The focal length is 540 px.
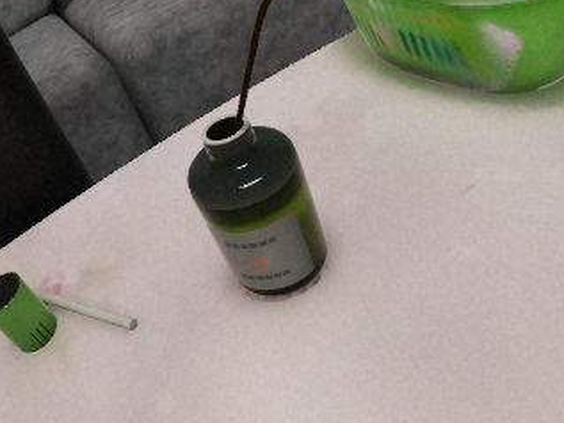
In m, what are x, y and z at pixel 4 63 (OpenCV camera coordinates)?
(-0.246, -0.134, 0.422)

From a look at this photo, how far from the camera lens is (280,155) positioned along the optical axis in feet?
0.849

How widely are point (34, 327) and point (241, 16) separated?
0.742 metres

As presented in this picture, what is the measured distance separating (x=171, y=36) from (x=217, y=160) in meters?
0.692

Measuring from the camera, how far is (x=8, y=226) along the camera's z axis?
0.478 metres

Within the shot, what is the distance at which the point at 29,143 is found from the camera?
17.89 inches

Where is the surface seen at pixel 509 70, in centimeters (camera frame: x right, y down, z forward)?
(16.3, -10.2, 35.3)

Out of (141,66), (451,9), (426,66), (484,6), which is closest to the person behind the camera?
(484,6)

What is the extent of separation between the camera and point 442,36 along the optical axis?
359 mm

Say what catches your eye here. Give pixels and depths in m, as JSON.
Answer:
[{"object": "pale grey-green stick", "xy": [95, 310], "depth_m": 0.328}, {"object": "green cylindrical container", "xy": [31, 329], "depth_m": 0.316}, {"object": "green bottle", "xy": [248, 226], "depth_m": 0.261}, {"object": "dark brown wire", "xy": [248, 66], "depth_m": 0.225}]

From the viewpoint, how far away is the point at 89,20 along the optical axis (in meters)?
1.051

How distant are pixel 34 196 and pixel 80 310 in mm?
190

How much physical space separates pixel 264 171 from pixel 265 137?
26 mm

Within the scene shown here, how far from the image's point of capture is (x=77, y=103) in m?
0.838

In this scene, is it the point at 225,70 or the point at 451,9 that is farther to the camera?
the point at 225,70

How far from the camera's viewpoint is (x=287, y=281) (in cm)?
29.1

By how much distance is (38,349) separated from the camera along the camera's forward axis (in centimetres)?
32.6

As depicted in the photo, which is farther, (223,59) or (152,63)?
(223,59)
